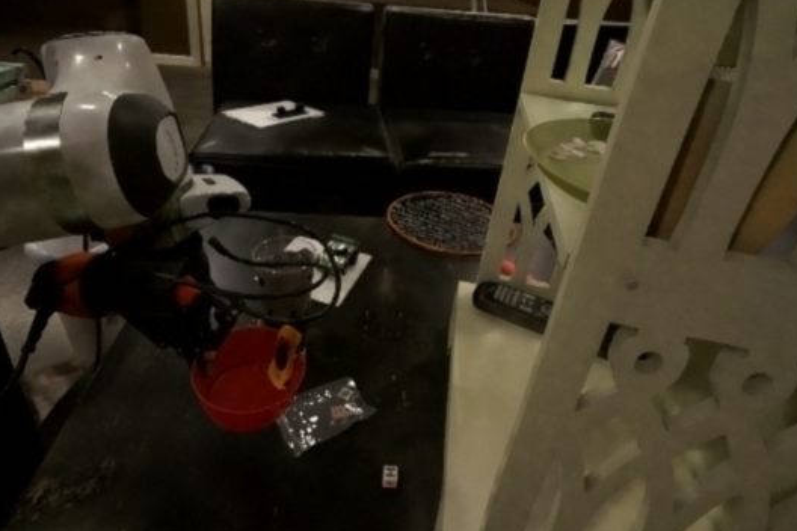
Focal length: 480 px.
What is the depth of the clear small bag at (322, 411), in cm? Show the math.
Actual size ≈ 10.9 cm
Edges: (282, 433), (359, 392)
Apparent size = √((359 - 282)² + (433 - 392)²) = 87 px
Distance = focal length × actual size / apparent size = 480 × 10.9 / 87 = 60.1 cm
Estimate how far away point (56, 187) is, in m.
0.290
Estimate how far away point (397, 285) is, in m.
0.875
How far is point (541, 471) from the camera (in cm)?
33.4
